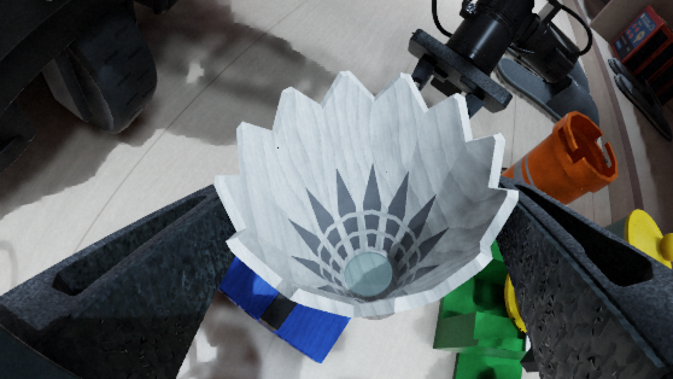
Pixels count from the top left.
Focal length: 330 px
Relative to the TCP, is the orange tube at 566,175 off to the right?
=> yes
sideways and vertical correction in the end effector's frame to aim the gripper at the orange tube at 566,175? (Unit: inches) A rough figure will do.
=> right by 7 inches, down by 3 inches
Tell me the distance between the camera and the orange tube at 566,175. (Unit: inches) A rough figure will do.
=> 11 inches
